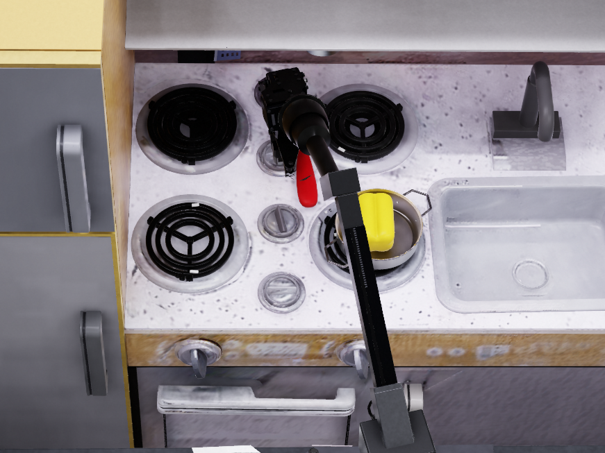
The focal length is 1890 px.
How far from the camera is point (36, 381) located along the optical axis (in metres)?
2.22

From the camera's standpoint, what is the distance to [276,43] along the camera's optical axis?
83.32 inches

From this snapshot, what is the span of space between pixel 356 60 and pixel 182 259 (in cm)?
36.4

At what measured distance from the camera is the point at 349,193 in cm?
183.3

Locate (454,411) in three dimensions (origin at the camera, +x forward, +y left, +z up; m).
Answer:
(2.315, -0.186, -0.226)

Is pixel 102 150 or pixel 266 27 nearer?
pixel 102 150

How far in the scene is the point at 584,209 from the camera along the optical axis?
90.25 inches

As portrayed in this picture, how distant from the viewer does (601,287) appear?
2.26 meters

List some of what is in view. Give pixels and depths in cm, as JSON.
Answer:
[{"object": "oven knob", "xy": [203, 354], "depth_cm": 216.6}]

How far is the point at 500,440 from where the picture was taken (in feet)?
7.81

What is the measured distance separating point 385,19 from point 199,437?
60.2 cm

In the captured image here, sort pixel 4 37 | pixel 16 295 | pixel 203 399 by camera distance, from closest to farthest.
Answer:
pixel 4 37
pixel 16 295
pixel 203 399

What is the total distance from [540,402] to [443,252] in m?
0.24

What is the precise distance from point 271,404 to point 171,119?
1.186 ft

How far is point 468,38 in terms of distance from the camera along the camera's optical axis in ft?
6.99

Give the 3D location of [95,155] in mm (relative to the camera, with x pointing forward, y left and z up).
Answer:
(1845, 202, 70)

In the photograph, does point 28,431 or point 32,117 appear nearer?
point 32,117

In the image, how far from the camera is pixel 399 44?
212.1 cm
